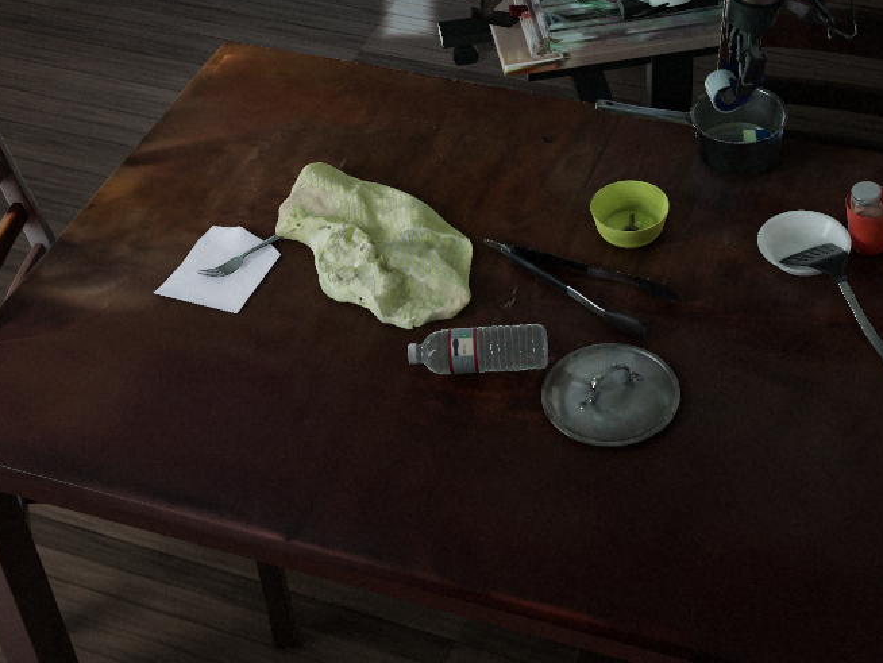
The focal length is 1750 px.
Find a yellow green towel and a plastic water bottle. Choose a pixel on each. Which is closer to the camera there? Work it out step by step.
Yellow green towel: pixel (369, 234), depth ≈ 272.0 cm
Plastic water bottle: pixel (459, 346), depth ≈ 245.2 cm
Depths: 245.2 < 272.0
Answer: plastic water bottle
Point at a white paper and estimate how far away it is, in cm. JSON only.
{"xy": [228, 295], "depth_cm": 265.1}
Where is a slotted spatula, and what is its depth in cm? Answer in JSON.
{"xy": [836, 265], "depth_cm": 253.5}
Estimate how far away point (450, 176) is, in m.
2.835
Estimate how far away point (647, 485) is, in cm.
231.0
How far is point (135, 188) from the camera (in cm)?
286.8
